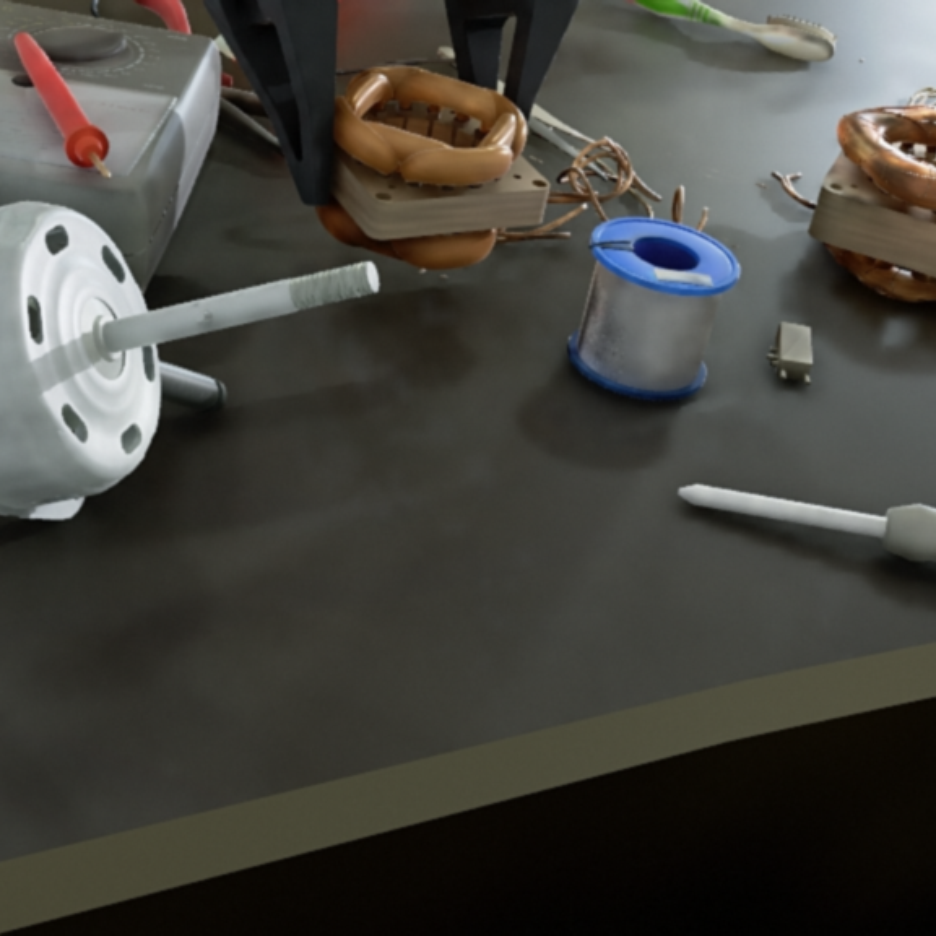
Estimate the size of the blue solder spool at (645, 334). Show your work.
Actual size: about 6.2 cm
Endpoints: (630, 396), (673, 222)
Size in pixels = sqrt((673 - 630)^2 + (396 - 222)^2) = 179 px
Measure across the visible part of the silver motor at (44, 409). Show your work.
Actual size: about 7.7 cm
Endpoints: (25, 518), (80, 214)
Size in pixels = sqrt((80 - 25)^2 + (518 - 214)^2) = 309 px
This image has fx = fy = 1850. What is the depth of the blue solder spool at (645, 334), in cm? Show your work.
Distance from the camera = focal length * actual size / size in pixels = 1850 * 6.2 / 179 = 64.1 cm
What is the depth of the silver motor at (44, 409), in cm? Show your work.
Distance from the camera = focal length * actual size / size in pixels = 1850 * 7.7 / 309 = 46.1 cm
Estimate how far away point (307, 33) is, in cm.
56.6
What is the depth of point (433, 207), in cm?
58.2
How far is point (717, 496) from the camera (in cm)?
54.5
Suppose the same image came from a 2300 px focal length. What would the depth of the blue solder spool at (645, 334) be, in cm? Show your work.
Distance from the camera = focal length * actual size / size in pixels = 2300 * 6.2 / 179 = 79.7 cm
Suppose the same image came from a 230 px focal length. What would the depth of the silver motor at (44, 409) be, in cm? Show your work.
Distance from the camera = focal length * actual size / size in pixels = 230 * 7.7 / 309 = 5.7 cm
